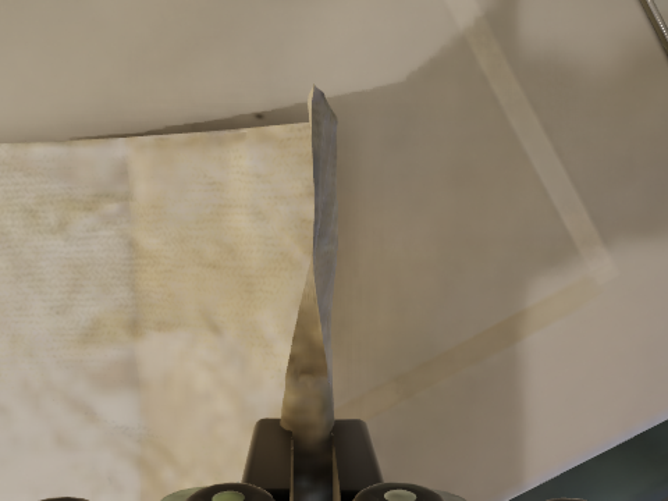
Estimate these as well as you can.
Operator: I'd like the distance from the camera to the spot at pixel (86, 131). Answer in m.
Robot: Close to 0.245 meters.
Operator: Depth of the spot at pixel (341, 468) from the viewer? Answer in m.
Robot: Looks like 0.118 meters.
Operator: How far is the spot at pixel (338, 294) away from the spot at pixel (269, 95)? Answer in m.
Robot: Roughly 0.064 meters.
Operator: Depth of the spot at pixel (547, 199) from the viewer? Answer in m.
Robot: The depth is 0.248 meters.
Operator: Work out how far the spot at pixel (109, 245) is from the camera's viewpoint. Answer in m.
Robot: The camera is 0.245 meters from the spot at pixel (109, 245).
Operator: How far from the camera would you say the spot at pixel (338, 294) is? Answer in m.
Robot: I'd say 0.250 meters.
Operator: Judge whether the spot at pixel (84, 390) lies more than 0.1 meters away from the camera. Write 1 for yes and 0 for no.
Robot: 1
Operator: Measure how far the spot at pixel (86, 131) and the spot at pixel (547, 199) are from each other. Answer in m.
Robot: ~0.140 meters
